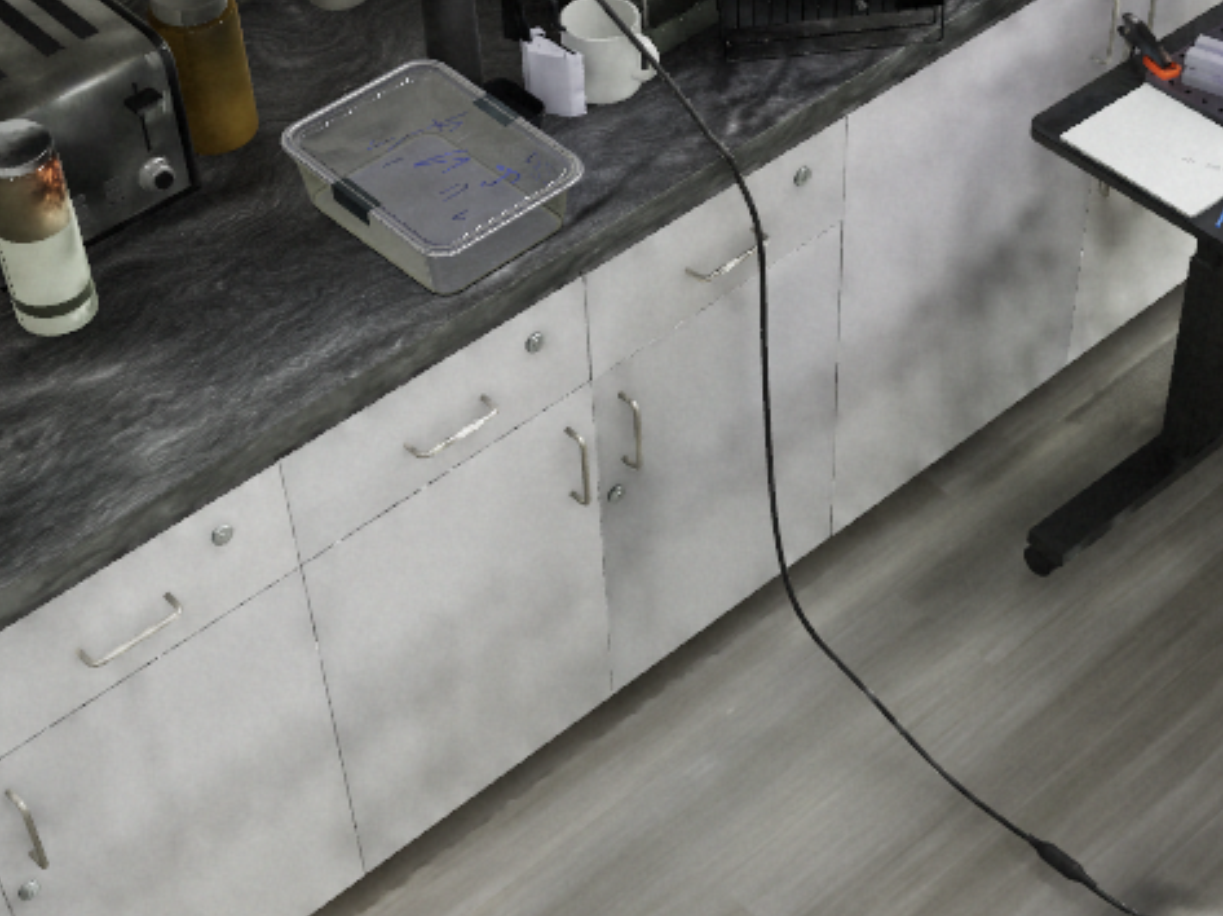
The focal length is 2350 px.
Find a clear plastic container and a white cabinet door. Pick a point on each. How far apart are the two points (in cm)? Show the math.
Clear plastic container: pixel (458, 192), depth ≈ 237.9 cm
White cabinet door: pixel (479, 637), depth ≈ 271.8 cm
Offset in the image plane ≈ 46.5 cm
Depth offset = 271.8 - 237.9 = 33.9 cm
Distance = √(offset in the image plane² + depth offset²) = √(46.5² + 33.9²) = 57.5 cm
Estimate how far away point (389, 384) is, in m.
2.349
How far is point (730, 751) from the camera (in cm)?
308.1
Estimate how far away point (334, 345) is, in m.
2.340
